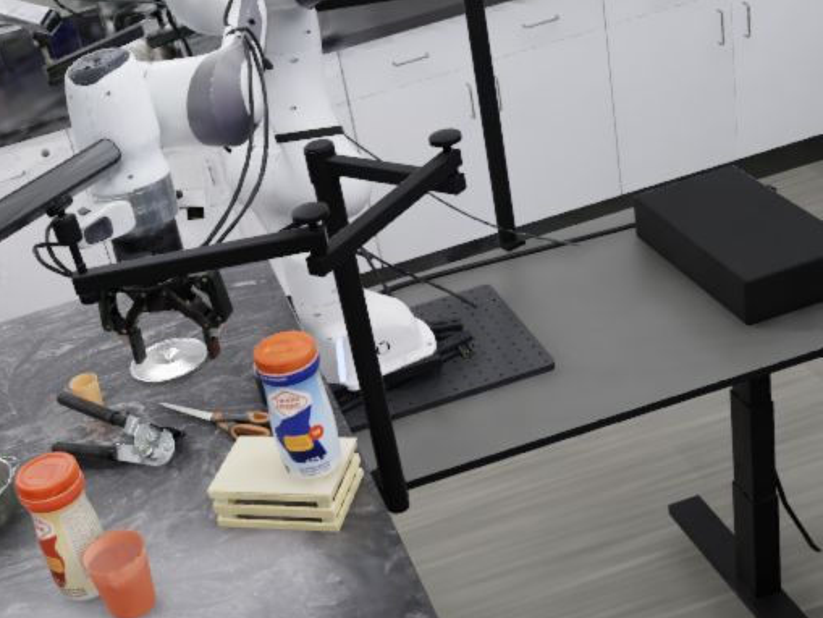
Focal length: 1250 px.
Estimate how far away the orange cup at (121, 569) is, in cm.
144.4
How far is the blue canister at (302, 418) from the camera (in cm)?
146.8
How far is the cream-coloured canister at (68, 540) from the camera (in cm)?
144.5
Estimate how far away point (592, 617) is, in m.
2.62
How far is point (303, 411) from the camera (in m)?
1.44
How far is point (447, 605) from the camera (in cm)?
273.8
